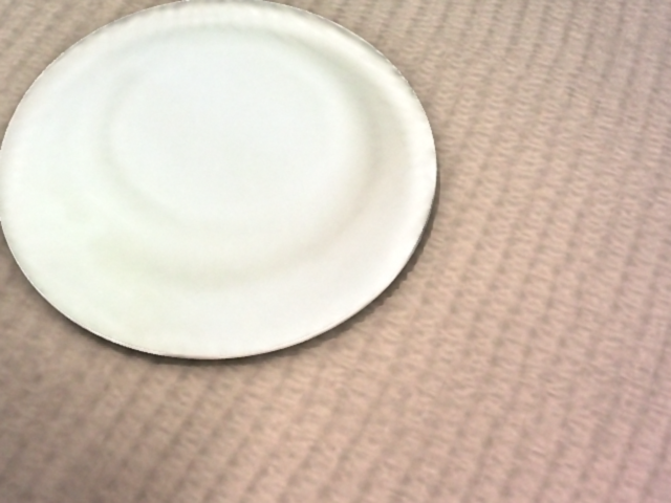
1. What's the camera depth reading for the white plate located at (241, 134) in cm?
41.5
2. Compute the depth of the point at (336, 418) in camera coordinates. Give it in cm.
36.0
3. From the camera, how far is the point at (484, 290) in cm?
38.9
4. What is the depth value of the point at (664, 376) in cm?
37.4
